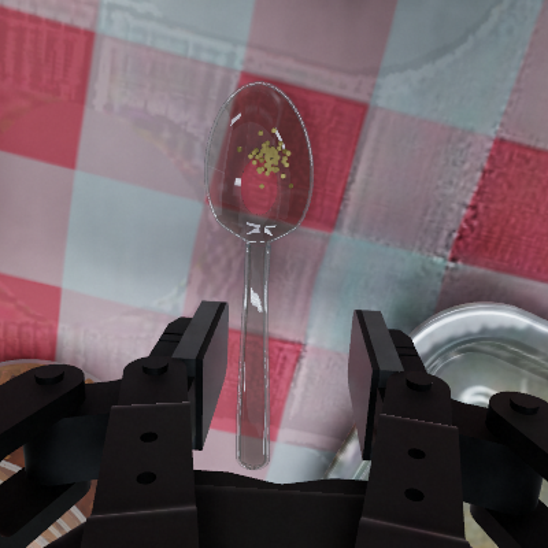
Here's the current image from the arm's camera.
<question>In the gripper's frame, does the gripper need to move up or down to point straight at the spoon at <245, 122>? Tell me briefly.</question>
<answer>The gripper should go up.</answer>
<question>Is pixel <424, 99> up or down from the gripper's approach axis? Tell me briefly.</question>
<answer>You'd move up.</answer>
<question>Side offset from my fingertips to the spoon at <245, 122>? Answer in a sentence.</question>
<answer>The sideways correction needed to align the end effector with the spoon at <245, 122> is 1.4 cm to the left.</answer>
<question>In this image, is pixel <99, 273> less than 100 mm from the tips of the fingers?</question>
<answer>Yep</answer>
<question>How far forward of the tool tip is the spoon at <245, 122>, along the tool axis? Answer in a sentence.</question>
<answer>Moving straight along its axis, the tool tip reaches the level of the spoon at <245, 122> after 3.7 cm.</answer>
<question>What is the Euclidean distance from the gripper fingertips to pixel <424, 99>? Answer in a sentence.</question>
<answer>Distance from the claw tips to pixel <424, 99> is estimated at 8.4 cm.</answer>
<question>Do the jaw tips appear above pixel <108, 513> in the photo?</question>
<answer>Yep.</answer>
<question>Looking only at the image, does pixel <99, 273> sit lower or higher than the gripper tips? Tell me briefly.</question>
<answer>In the image, pixel <99, 273> appears higher than the gripper tips.</answer>
